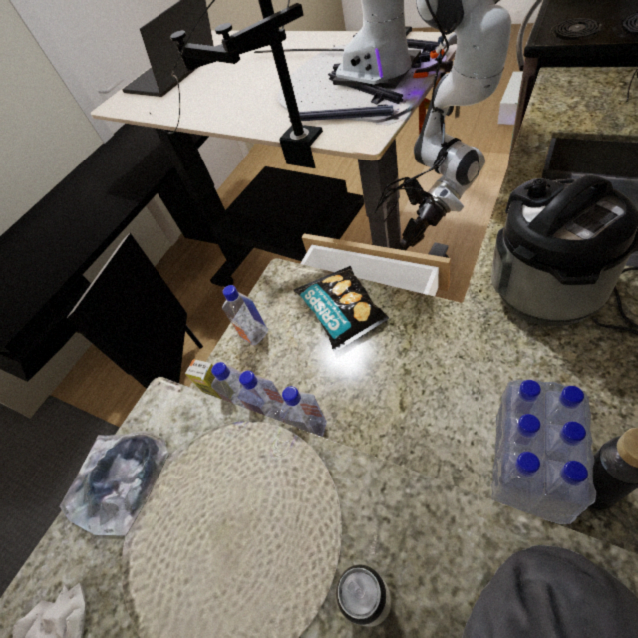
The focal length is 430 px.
1. How far is the pressure cooker @ 554,233 from me, looking through this camera in centimetres? Round it.
81
2. What's the camera's distance to the kitchen appliance @ 535,296 in centimetres? Round it.
89
3. How far off is the round woven placemat @ 223,502 from whoever took this picture in centimetres? Round it.
76
4. From where this photo was taken, how far away is the spot at pixel 527,397 in centimetres? Round it.
70
5. What's the depth to the spot at pixel 349,256 in centimetres? Round it.
130
6. Which is further off, the spot at pixel 541,18 or the bagged cable @ 119,478?
spot at pixel 541,18
7. Which one is farther, camera-wise: the spot at pixel 380,26 or the spot at pixel 40,560?
spot at pixel 380,26
8. whats closer to the camera the spot at pixel 536,212 or the spot at pixel 416,629
spot at pixel 416,629
